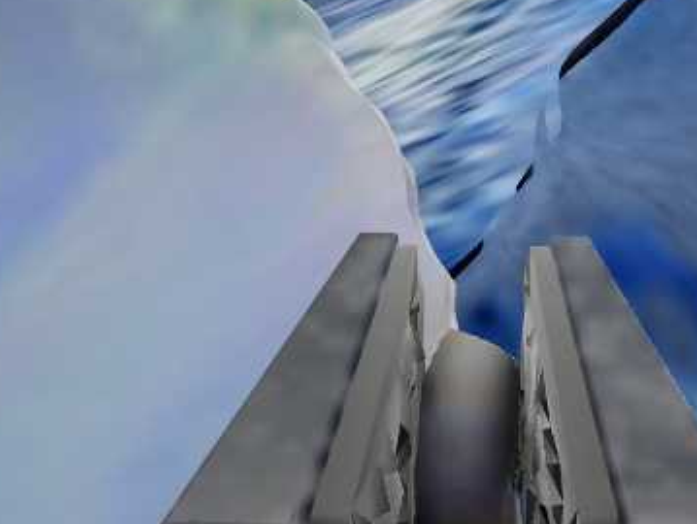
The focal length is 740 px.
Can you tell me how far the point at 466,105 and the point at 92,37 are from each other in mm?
76

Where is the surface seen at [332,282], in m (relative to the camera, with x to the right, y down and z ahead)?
(-0.001, 0.002, 0.064)

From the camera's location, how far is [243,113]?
131mm

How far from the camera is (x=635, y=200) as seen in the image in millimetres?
171

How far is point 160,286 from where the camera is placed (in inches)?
4.76

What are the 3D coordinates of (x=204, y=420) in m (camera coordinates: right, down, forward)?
(-0.020, 0.023, 0.108)

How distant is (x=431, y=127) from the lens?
174mm

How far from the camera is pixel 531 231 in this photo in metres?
0.162

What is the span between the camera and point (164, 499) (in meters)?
0.105

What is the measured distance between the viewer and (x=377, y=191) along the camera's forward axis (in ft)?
0.389

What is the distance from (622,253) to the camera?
0.170 metres

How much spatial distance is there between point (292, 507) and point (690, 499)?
0.065 ft

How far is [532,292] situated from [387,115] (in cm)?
12.0

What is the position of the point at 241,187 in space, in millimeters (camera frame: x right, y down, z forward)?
(-16, -11, 126)

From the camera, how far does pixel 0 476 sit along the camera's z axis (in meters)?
0.113
